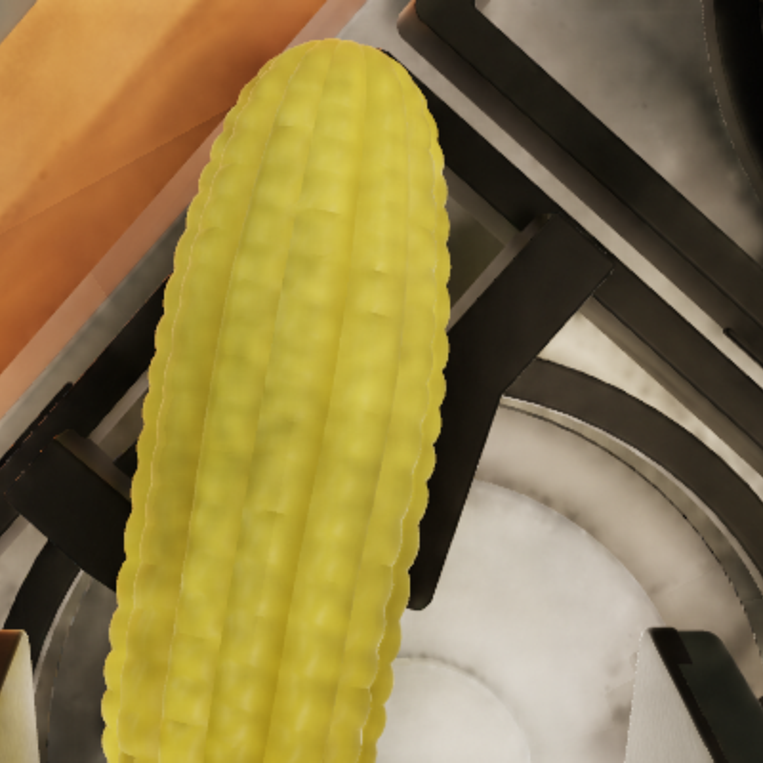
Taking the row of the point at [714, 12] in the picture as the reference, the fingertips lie below it.
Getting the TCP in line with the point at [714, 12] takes 0.049 m to the right and 0.068 m up.
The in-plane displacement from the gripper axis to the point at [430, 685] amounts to 0.014 m to the right and 0.016 m down.
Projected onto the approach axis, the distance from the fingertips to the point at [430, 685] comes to 0.025 m.
